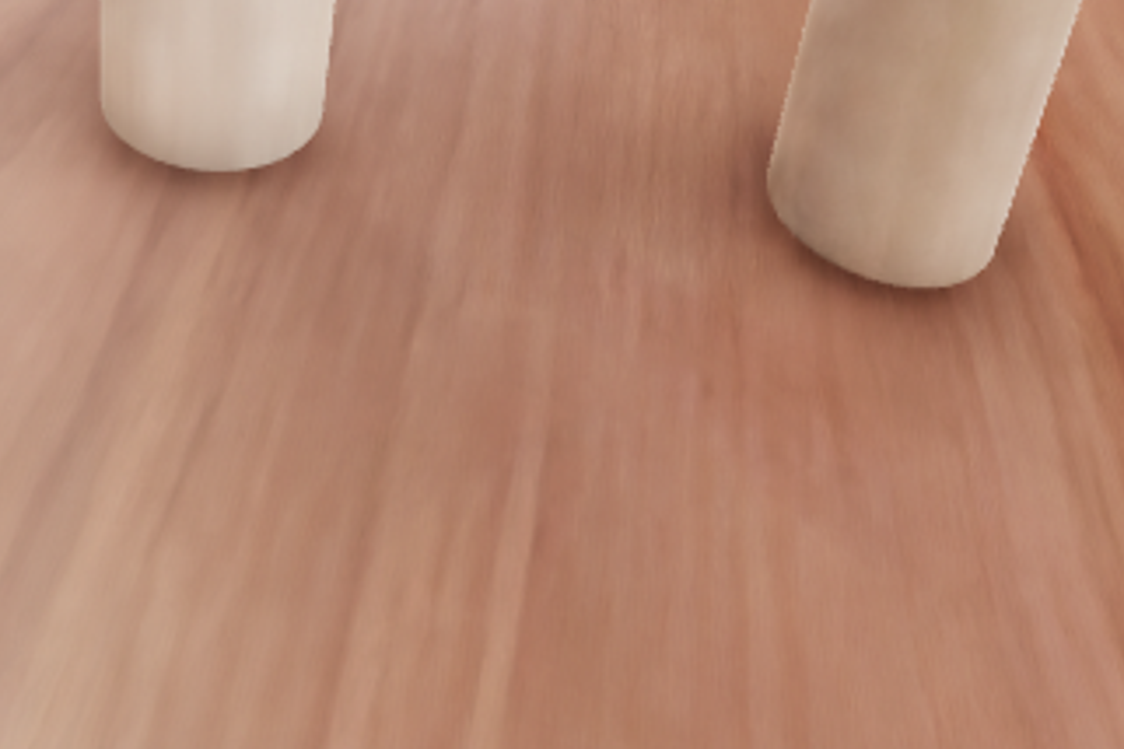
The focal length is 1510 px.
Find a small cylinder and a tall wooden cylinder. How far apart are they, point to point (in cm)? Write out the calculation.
Small cylinder: at (190, 64), depth: about 17.9 cm
Tall wooden cylinder: at (940, 113), depth: about 18.0 cm
Difference across the image: about 8.9 cm
Depth difference = 18.0 - 17.9 = 0.1 cm
Straight-line distance = sqrt(difference across the image^2 + depth difference^2) = sqrt(8.9^2 + 0.1^2) = 8.9 cm
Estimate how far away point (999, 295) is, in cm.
19.6
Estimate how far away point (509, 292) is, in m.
0.182
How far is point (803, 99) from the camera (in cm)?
19.2
